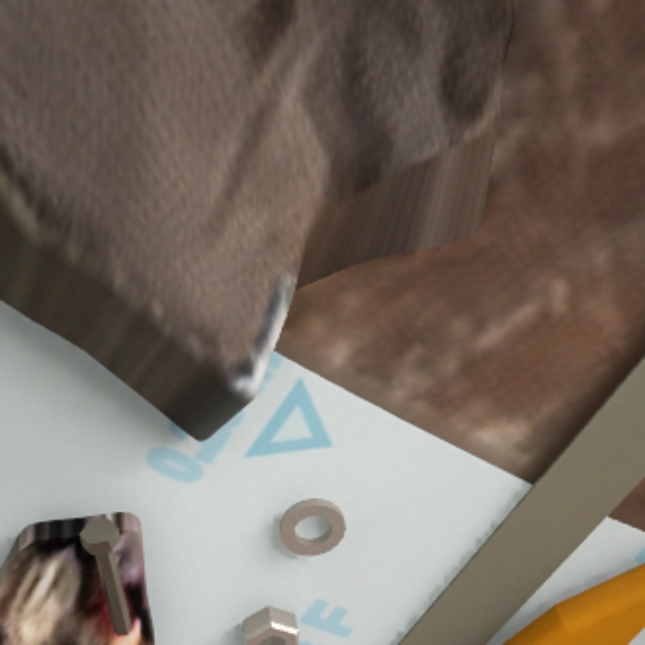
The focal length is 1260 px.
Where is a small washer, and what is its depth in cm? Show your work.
Pixel: (303, 548)
Endpoints: (279, 527), (345, 527)
Size in the image = 345 - 279 = 66 px
Physical size ≈ 1.4 cm
Distance from the camera = focal length · physical size / size in the image = 1260 · 1.4 / 66 = 26.7 cm
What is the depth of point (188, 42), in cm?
19.2
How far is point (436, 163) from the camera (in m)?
0.23
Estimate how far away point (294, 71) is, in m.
0.21
